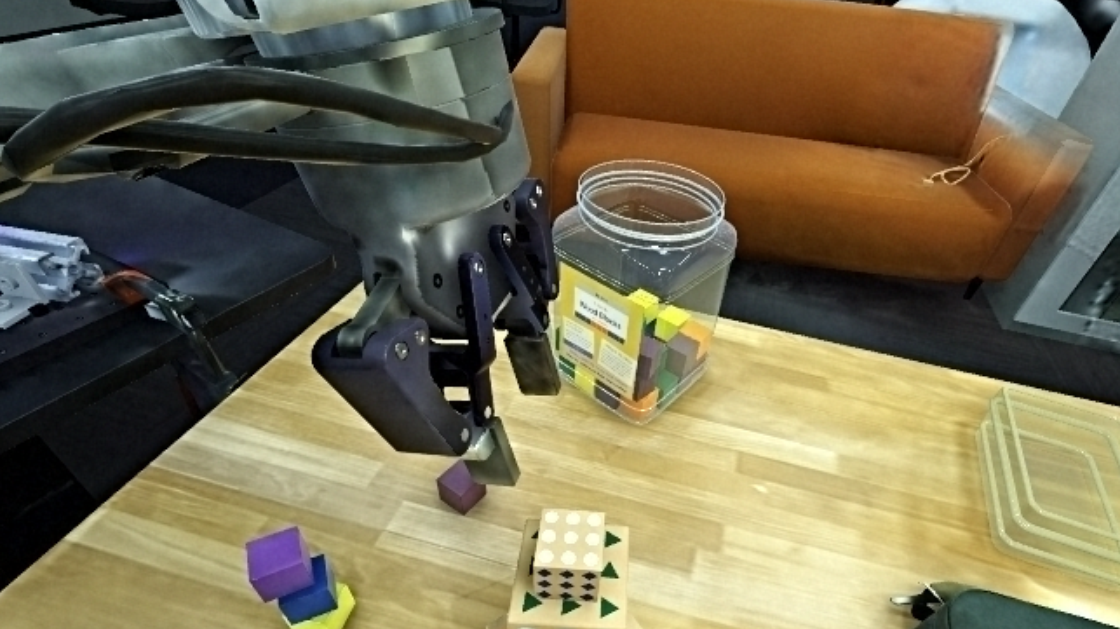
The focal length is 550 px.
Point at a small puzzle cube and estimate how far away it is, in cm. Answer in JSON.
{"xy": [558, 558], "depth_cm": 23.7}
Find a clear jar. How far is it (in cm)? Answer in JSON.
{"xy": [634, 340], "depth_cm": 44.3}
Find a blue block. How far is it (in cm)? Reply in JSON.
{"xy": [312, 607], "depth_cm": 32.0}
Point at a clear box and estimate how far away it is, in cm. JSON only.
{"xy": [1070, 502], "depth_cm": 41.2}
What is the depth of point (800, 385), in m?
0.573
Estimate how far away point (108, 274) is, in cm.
49.5
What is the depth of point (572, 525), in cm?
24.9
